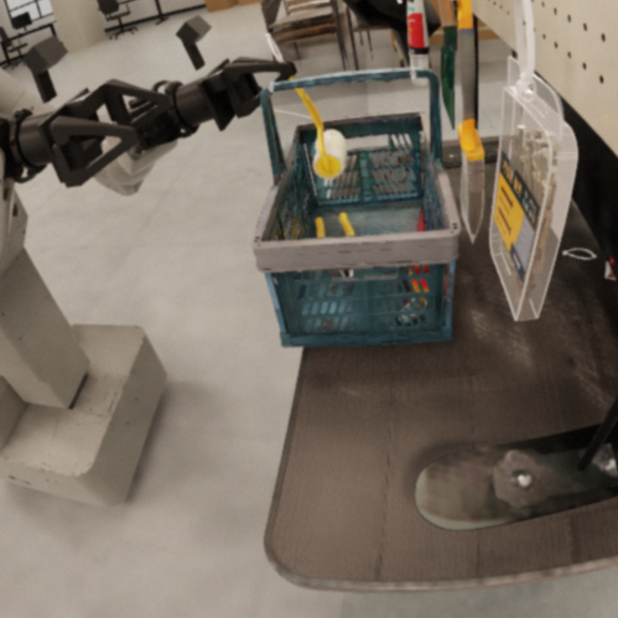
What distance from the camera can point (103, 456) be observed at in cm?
102.1

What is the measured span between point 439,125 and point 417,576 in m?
0.435

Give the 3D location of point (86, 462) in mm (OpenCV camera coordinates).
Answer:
(-497, 387, 978)

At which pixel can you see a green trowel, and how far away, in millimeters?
[447, 95], 512 millimeters

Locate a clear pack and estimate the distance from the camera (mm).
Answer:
(539, 219), 177 mm

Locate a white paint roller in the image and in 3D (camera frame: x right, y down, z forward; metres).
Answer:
[328, 162], at (0.026, -0.177, 0.549)

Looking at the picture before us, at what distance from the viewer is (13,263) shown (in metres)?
0.866

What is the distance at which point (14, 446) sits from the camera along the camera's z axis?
1.012 m

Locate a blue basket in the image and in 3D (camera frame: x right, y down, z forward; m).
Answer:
(359, 317), at (0.055, 0.010, 0.508)

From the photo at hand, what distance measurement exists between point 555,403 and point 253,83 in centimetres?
50.5

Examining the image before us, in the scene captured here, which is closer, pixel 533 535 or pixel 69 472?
pixel 533 535

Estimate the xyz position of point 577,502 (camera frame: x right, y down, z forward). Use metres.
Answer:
(0.233, 0.184, 0.348)

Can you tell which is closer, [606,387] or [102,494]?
[606,387]

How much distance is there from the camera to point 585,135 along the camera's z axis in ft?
1.692

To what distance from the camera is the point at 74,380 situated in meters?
1.089

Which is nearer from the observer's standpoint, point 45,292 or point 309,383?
point 309,383

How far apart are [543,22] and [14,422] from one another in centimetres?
134.0

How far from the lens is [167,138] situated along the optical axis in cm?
57.0

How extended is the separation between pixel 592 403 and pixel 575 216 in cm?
31.9

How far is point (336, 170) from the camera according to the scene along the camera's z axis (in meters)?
0.558

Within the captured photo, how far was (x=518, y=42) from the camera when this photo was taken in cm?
16.2
